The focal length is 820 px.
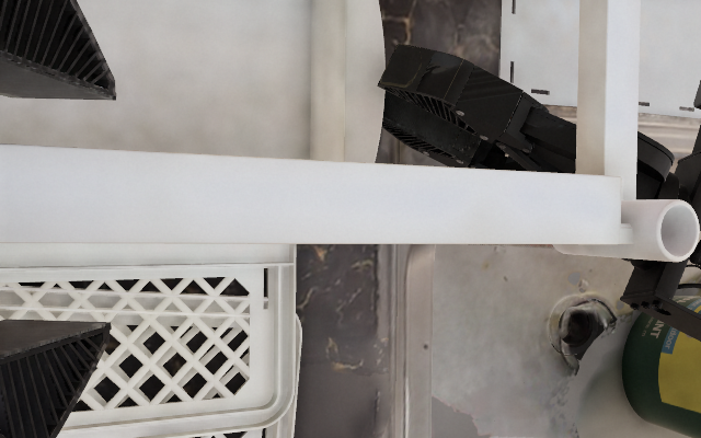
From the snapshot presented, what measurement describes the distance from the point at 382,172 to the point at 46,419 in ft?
0.35

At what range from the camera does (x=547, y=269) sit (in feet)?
2.65

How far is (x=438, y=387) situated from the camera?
753mm

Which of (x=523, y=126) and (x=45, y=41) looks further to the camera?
(x=523, y=126)

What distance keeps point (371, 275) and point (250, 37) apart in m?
0.18

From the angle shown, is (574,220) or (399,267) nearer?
(574,220)

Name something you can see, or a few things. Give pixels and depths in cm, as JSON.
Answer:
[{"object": "white lattice panel", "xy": [266, 378], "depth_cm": 51.6}]

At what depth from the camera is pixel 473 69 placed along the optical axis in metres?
0.42

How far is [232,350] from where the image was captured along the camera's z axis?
517mm

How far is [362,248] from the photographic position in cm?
55.7

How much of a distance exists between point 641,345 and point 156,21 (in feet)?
1.97

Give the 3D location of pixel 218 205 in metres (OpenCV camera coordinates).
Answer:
(-0.033, -0.003, 0.206)

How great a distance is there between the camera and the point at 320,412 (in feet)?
1.79

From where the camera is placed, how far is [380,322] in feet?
1.85

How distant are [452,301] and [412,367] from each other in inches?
7.57

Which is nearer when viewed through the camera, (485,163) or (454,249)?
(485,163)

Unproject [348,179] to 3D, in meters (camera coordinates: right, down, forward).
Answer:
(0.000, -0.011, 0.223)

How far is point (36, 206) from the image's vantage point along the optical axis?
187mm
